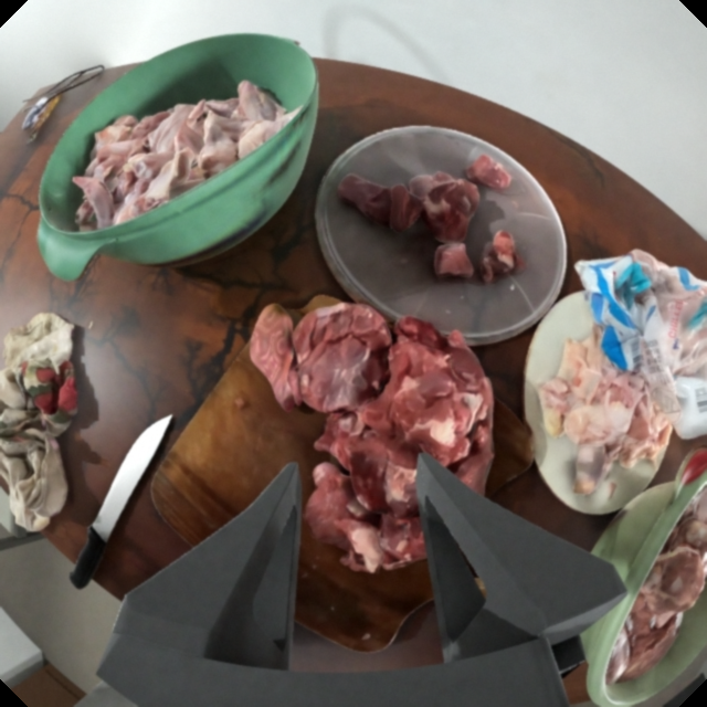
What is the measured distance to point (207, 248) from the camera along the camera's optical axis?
245 mm

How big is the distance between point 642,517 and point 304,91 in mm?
524

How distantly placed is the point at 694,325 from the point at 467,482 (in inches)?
8.84

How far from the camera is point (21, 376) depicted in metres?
0.231

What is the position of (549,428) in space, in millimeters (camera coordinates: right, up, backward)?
(181, -69, -263)

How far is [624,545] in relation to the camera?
19.3 centimetres

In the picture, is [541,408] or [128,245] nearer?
[128,245]

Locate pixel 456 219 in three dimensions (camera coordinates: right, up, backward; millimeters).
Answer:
(96, 125, -281)

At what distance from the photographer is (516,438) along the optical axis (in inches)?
9.98

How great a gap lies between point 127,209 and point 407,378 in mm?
268

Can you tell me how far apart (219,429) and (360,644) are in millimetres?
231

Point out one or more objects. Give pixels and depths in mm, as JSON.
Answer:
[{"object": "beige towel", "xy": [39, 408], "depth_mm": 246}, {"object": "green bowl", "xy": [253, 191], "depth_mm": 211}]

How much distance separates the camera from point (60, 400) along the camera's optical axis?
0.245 meters

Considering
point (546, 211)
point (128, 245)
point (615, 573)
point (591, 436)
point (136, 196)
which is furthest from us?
point (546, 211)

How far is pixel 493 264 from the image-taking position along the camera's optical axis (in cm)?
28.9

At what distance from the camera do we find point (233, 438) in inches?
9.89

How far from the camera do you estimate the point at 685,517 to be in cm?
18.7
